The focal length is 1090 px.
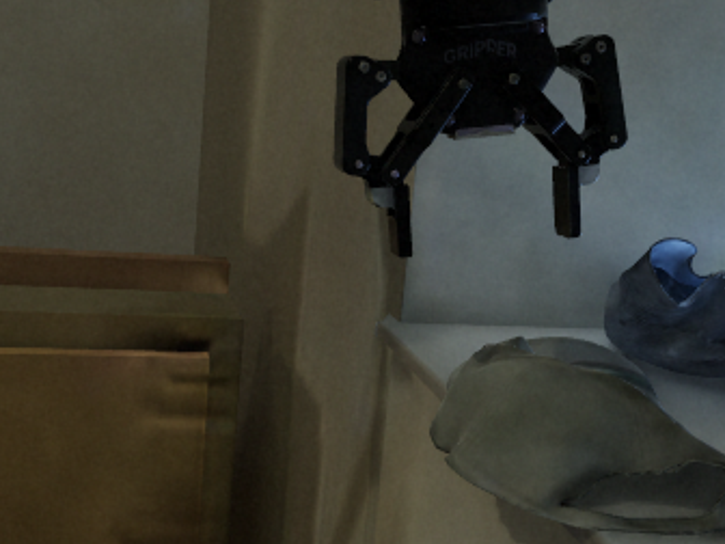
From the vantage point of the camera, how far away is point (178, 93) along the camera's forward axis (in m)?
2.436

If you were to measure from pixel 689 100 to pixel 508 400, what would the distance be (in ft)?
1.467

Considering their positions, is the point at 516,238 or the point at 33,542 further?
the point at 33,542

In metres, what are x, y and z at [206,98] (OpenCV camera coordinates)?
(-0.344, -0.382, 2.400)

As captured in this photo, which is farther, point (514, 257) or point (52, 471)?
point (52, 471)

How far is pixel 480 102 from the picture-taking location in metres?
0.553

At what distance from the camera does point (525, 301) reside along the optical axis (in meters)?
0.881

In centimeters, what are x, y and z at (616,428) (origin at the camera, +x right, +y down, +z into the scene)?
(12.0, 7.4, 51.5)

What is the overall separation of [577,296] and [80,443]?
567 mm

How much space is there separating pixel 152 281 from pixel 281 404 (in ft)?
0.727

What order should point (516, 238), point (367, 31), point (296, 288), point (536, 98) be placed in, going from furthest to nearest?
1. point (296, 288)
2. point (367, 31)
3. point (516, 238)
4. point (536, 98)

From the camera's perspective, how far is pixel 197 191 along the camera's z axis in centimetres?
248.8

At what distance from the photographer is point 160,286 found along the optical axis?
1.353m

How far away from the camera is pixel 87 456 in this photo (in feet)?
3.806

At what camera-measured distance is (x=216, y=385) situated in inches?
48.00

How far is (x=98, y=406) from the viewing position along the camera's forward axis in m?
1.152

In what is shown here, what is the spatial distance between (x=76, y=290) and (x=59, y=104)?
1.216 metres

